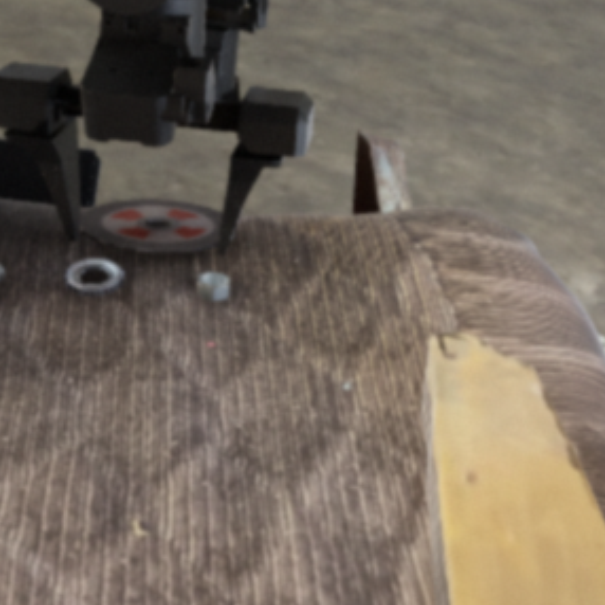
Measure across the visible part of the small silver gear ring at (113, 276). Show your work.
True span: about 3.5 cm
Opposite edges: (63, 277), (124, 277)
Span in pixels = 124 - 63 = 61 px
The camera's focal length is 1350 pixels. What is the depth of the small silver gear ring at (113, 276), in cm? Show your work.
Distance = focal length * true span / span in pixels = 1350 * 3.5 / 61 = 77.5 cm
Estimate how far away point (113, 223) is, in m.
0.852
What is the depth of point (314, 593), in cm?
59.6
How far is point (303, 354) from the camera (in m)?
0.768
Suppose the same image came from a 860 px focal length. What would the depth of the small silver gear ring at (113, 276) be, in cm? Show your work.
Distance = focal length * true span / span in pixels = 860 * 3.5 / 61 = 49.3 cm
